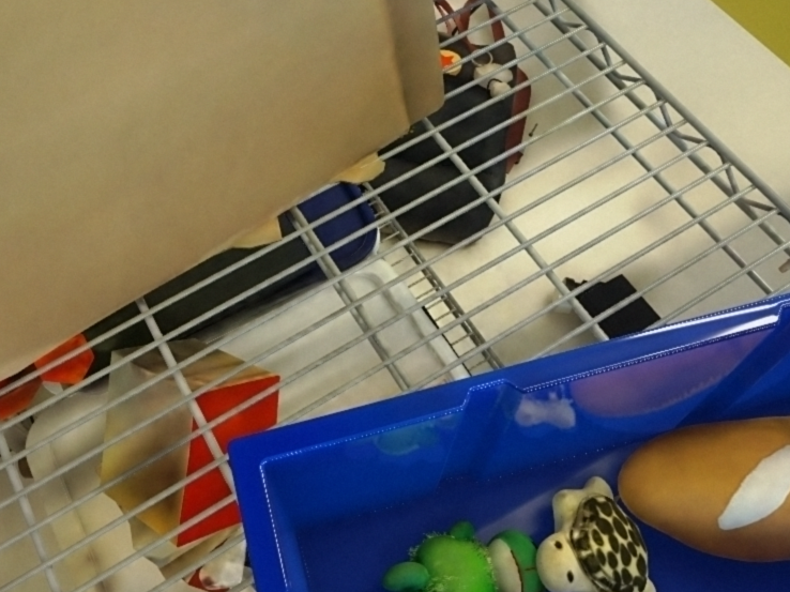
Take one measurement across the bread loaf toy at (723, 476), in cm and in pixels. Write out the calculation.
Physical size ~ 6.1 cm
Opposite edges: (723, 422), (723, 557)
Size in the image = 557 - 422 = 135 px
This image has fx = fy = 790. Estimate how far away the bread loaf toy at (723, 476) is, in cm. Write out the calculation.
Depth = focal length * physical size / size in the image = 790 * 6.1 / 135 = 35.7 cm
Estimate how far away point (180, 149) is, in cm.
45.2
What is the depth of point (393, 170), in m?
1.23
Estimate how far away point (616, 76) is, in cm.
57.6
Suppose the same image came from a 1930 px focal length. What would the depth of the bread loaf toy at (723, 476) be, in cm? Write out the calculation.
Depth = focal length * physical size / size in the image = 1930 * 6.1 / 135 = 87.2 cm
